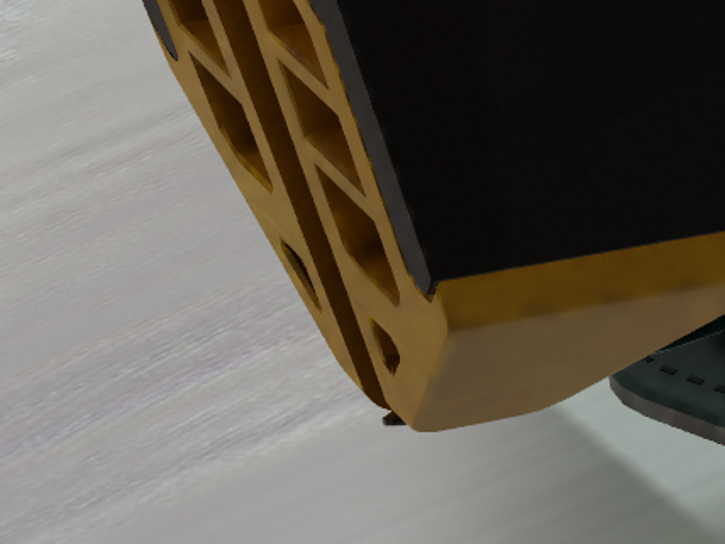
lens-to-point at [505, 380] distance - 35.3 centimeters
Euclidean distance the point at [285, 119] to the point at [600, 253] - 2.9 centimeters
the point at [600, 253] depth estimate - 33.4 centimeters
camera range to the point at [510, 153] - 32.4 centimeters
